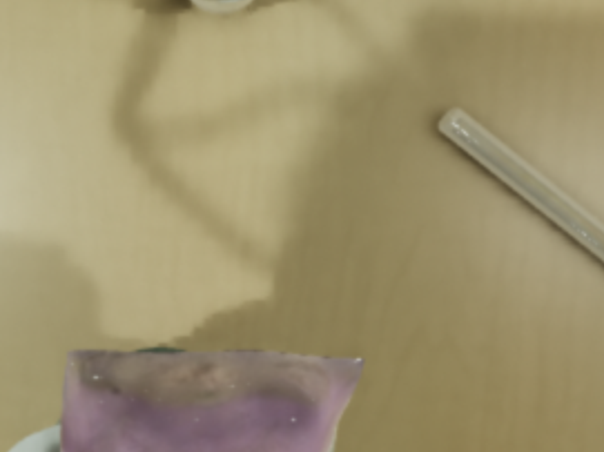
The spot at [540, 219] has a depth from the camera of 26 centimeters.
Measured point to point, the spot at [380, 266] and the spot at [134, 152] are 10 centimeters apart.
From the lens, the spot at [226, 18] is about 23 centimeters away.
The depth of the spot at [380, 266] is 25 centimeters.
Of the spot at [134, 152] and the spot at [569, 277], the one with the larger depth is the spot at [569, 277].
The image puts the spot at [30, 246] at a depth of 22 centimeters.
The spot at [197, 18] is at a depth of 22 centimeters.
